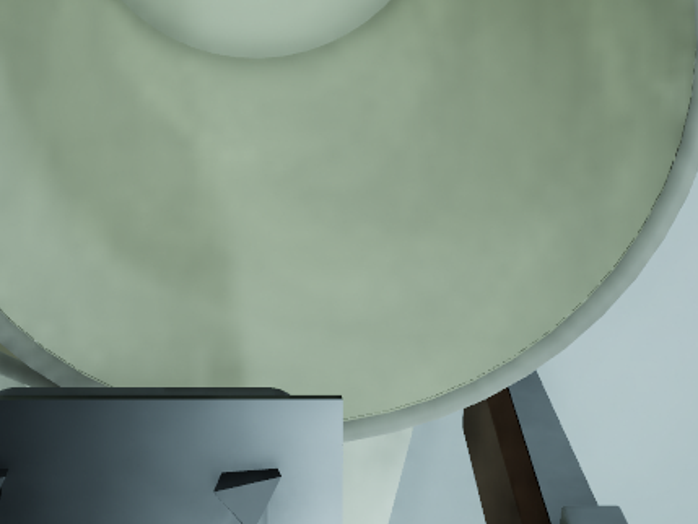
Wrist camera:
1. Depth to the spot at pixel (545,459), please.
15.7cm
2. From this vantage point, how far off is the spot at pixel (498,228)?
14.7cm
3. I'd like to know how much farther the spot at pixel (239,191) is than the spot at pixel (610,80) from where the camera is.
3.0cm
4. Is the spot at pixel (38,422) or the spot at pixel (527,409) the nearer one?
the spot at pixel (38,422)
